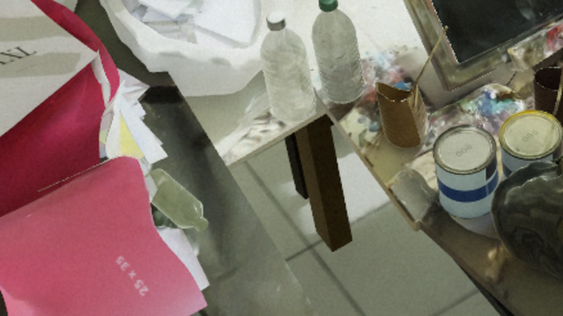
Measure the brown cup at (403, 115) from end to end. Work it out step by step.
True size ≈ 9.7 cm
Edge pixels: (398, 88), (410, 147)
Size in pixels = sqrt((410 - 398)^2 + (147 - 88)^2) = 60 px
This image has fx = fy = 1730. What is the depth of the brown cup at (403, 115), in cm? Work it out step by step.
Depth = focal length * true size / size in pixels = 1730 * 9.7 / 60 = 279.7 cm
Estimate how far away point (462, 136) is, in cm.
264.6
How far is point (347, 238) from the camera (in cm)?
356.8
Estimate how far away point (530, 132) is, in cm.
264.0
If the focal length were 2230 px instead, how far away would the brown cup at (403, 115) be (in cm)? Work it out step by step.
Depth = focal length * true size / size in pixels = 2230 * 9.7 / 60 = 360.5 cm
